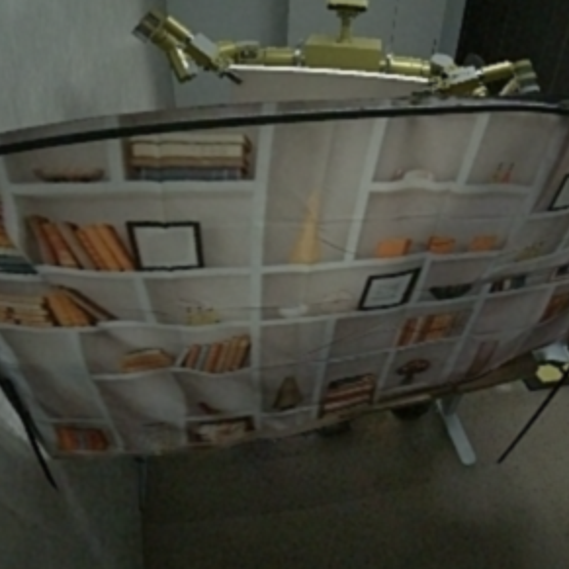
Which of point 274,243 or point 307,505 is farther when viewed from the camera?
point 307,505

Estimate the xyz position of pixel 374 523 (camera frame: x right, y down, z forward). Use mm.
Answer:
(341, 1025, 1756)

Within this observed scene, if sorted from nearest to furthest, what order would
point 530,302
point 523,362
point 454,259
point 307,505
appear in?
point 454,259
point 530,302
point 523,362
point 307,505

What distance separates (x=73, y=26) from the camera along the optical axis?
4.640 ft

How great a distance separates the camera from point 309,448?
6.652 ft

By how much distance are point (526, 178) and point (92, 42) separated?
1.769m

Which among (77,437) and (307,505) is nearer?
(77,437)

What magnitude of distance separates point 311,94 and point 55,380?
1098 millimetres

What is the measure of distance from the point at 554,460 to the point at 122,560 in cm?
195.1

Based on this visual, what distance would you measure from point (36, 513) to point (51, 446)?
0.190 metres

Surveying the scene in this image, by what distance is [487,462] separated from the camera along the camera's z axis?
189.0 cm

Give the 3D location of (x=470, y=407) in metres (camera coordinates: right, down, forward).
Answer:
(0.906, 0.635, 2.107)

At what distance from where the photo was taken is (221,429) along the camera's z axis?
44.84 inches

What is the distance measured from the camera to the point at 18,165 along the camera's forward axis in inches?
21.37

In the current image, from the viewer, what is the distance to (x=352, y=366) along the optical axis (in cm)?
106.2

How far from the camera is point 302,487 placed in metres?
1.895

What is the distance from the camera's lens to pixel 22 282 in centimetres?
68.8

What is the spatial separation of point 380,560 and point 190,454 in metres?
0.957

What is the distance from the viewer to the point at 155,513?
1821mm

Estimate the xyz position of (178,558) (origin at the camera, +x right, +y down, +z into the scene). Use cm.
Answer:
(-48.7, 114.4, 168.0)

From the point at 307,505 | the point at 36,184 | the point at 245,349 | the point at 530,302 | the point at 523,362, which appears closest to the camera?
the point at 36,184

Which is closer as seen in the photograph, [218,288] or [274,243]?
[274,243]

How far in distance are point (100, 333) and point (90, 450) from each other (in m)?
0.512
